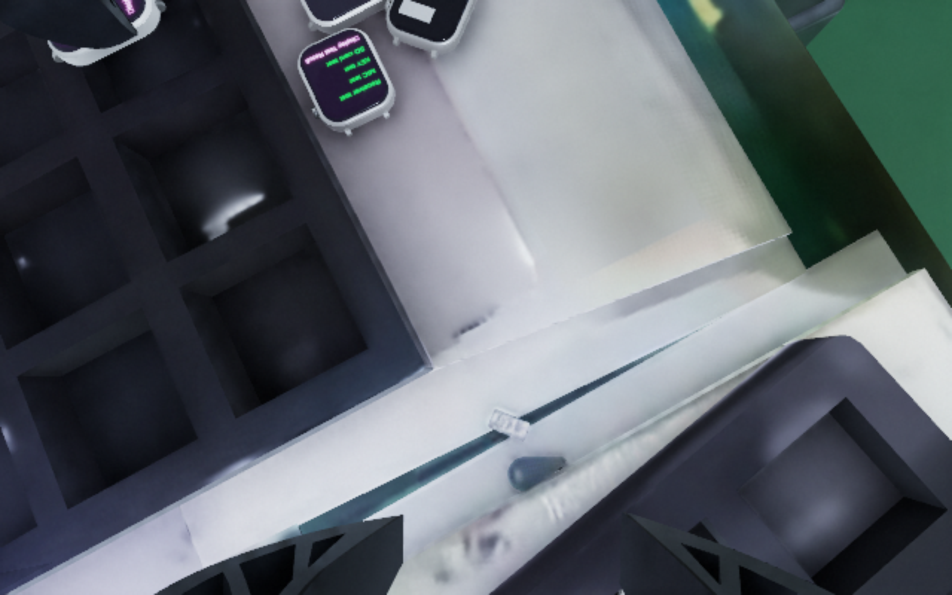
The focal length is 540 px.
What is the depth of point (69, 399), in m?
0.239
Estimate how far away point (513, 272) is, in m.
0.246
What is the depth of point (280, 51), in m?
0.267
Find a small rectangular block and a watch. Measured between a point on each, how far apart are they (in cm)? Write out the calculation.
Small rectangular block: pixel (503, 418), depth ≈ 24.9 cm
Watch: pixel (345, 97), depth ≈ 24.8 cm
Difference across the image ≈ 16.5 cm
Depth difference = 24.9 − 24.8 = 0.1 cm
Distance = √(difference across the image² + depth difference²) = √(16.5² + 0.1²) = 16.5 cm
